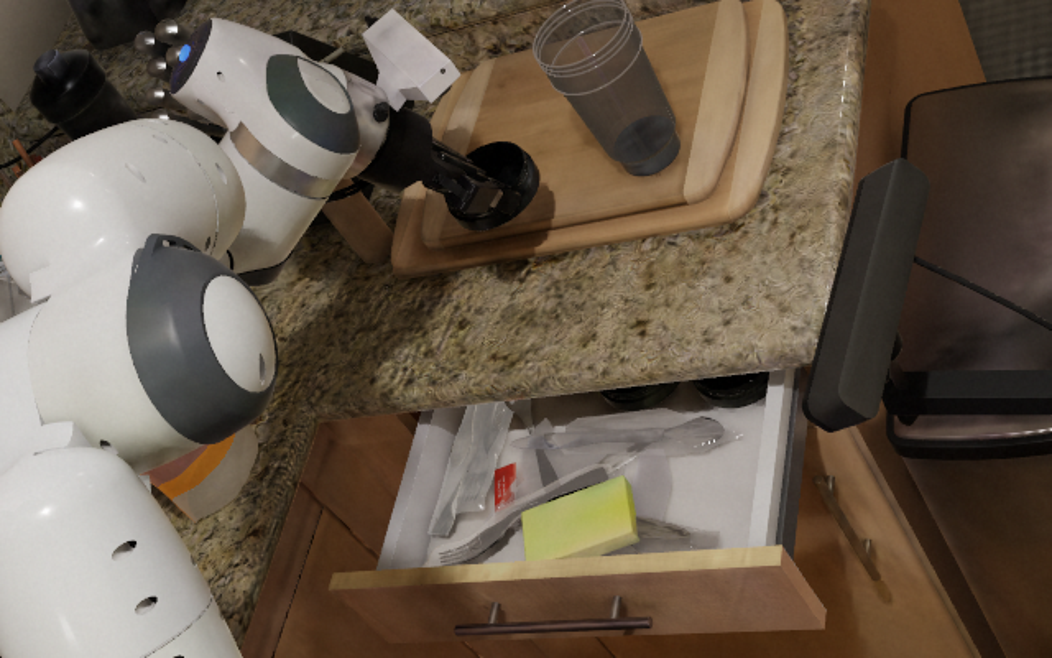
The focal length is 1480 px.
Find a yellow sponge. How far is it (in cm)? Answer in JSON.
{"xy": [612, 523], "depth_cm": 140.2}
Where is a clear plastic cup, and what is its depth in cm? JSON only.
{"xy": [646, 139], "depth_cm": 143.7}
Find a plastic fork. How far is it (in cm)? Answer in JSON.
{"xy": [479, 545], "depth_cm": 147.3}
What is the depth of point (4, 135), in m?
2.046
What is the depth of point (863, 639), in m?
1.781
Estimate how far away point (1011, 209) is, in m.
1.555
